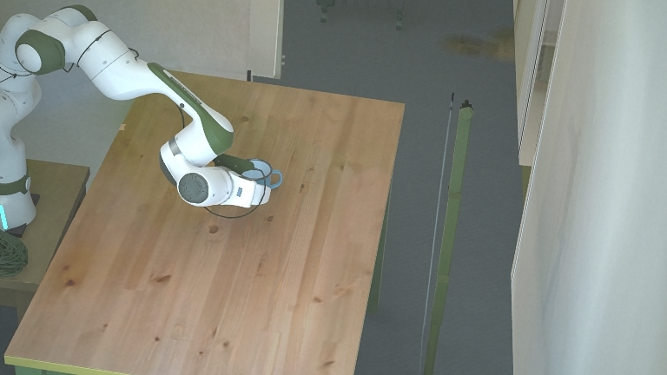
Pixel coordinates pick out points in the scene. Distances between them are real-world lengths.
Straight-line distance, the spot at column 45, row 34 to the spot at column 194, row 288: 66cm.
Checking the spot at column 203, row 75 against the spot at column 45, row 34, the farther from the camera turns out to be the spot at column 203, row 75.
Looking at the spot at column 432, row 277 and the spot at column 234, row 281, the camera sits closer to the spot at column 234, row 281.
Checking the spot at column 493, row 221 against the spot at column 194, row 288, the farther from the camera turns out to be the spot at column 493, row 221.
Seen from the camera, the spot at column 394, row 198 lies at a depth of 447cm.
